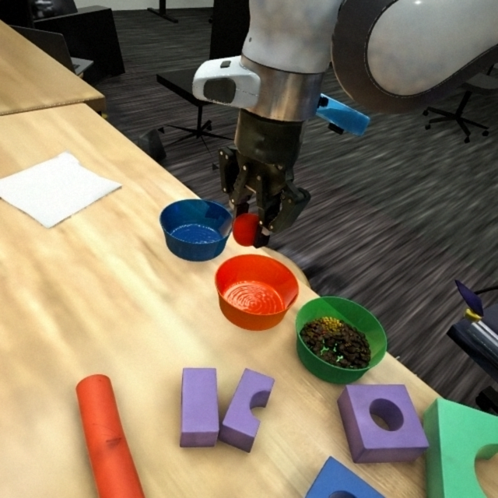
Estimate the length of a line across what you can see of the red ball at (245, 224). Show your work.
Real span ≈ 4.2 cm
Edge pixels: (240, 244), (248, 213)
Span in pixels = sqrt((248 - 240)^2 + (244 - 213)^2) = 32 px
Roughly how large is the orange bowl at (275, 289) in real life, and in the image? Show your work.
Real span ≈ 11.8 cm
Edge pixels: (217, 292), (298, 292)
Span in pixels = 298 - 217 = 81 px
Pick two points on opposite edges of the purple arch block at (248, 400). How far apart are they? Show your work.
Real span ≈ 8.3 cm
Edge pixels: (233, 446), (258, 372)
Span in pixels = sqrt((258 - 233)^2 + (446 - 372)^2) = 78 px
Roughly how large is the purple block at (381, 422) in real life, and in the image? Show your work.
Real span ≈ 8.5 cm
Edge pixels: (345, 432), (417, 413)
Span in pixels = sqrt((417 - 345)^2 + (432 - 413)^2) = 74 px
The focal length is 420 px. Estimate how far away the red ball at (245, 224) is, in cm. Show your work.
Distance from the camera = focal length * real span / span in pixels = 420 * 4.2 / 32 = 55.1 cm
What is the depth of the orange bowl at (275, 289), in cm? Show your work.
Distance from the camera = focal length * real span / span in pixels = 420 * 11.8 / 81 = 61.2 cm
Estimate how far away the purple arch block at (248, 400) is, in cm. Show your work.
Distance from the camera = focal length * real span / span in pixels = 420 * 8.3 / 78 = 44.7 cm
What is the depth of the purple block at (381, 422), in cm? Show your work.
Distance from the camera = focal length * real span / span in pixels = 420 * 8.5 / 74 = 48.2 cm
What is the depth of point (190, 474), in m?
0.436
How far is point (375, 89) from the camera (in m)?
0.304
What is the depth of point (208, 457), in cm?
45.1
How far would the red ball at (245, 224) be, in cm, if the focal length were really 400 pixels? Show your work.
Distance from the camera = focal length * real span / span in pixels = 400 * 4.2 / 32 = 52.5 cm
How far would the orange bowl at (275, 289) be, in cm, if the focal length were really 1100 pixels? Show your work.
Distance from the camera = focal length * real span / span in pixels = 1100 * 11.8 / 81 = 160.2 cm
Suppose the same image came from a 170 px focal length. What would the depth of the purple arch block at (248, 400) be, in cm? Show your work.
Distance from the camera = focal length * real span / span in pixels = 170 * 8.3 / 78 = 18.1 cm
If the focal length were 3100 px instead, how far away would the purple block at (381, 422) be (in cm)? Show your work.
Distance from the camera = focal length * real span / span in pixels = 3100 * 8.5 / 74 = 356.1 cm
